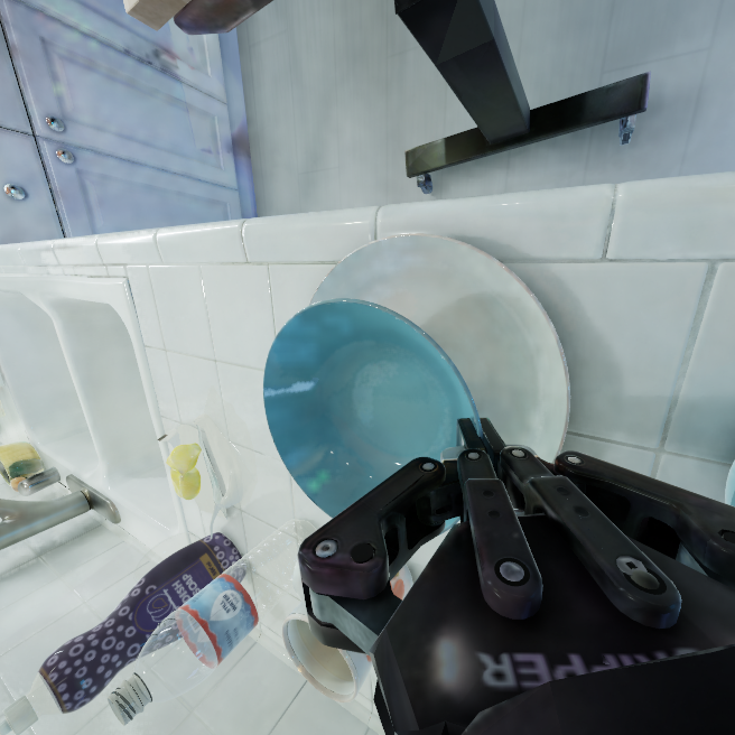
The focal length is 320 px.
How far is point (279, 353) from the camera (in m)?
0.197
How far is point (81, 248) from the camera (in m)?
0.478
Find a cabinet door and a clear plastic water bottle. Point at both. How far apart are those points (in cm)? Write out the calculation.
Cabinet door: at (195, 142), depth: about 120.3 cm
Clear plastic water bottle: at (247, 599), depth: about 30.1 cm
Offset across the image: about 127.7 cm
Depth offset = 120.3 - 30.1 = 90.2 cm
Total distance = sqrt(offset across the image^2 + depth offset^2) = sqrt(127.7^2 + 90.2^2) = 156.3 cm
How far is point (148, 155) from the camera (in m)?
1.085
